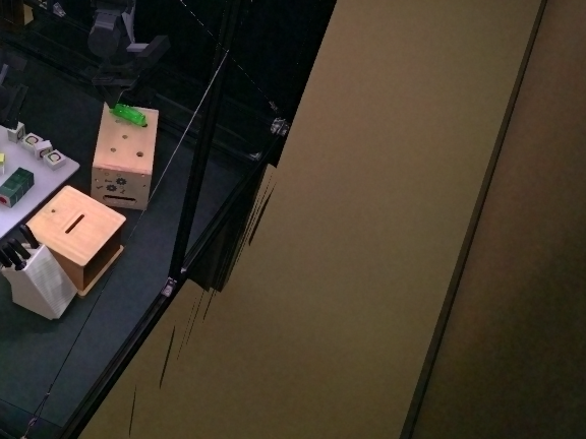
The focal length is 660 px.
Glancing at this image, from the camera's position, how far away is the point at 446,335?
2.306 m

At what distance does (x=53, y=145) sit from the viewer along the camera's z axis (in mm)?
1555

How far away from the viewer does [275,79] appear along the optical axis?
1705mm

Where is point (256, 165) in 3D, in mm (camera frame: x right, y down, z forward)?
(-92, -139, 1668)

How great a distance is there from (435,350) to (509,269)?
46.6 cm

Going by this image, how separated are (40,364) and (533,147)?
1.934m

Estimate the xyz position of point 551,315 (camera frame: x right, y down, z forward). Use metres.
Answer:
(0.571, 0.212, 1.479)

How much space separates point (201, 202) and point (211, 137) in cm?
52.3

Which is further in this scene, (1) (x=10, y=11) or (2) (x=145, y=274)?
(1) (x=10, y=11)

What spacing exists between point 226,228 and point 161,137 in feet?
1.449

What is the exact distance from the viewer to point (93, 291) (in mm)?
1346

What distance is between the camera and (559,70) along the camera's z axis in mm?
2742

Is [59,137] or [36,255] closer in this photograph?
[36,255]

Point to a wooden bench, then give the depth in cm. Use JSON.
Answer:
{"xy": [116, 136], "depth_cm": 145.6}

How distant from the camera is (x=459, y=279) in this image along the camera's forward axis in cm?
252.9

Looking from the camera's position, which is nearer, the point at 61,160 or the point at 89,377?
the point at 89,377

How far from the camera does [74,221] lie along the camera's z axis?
1306 millimetres

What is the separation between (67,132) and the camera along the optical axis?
1593 mm
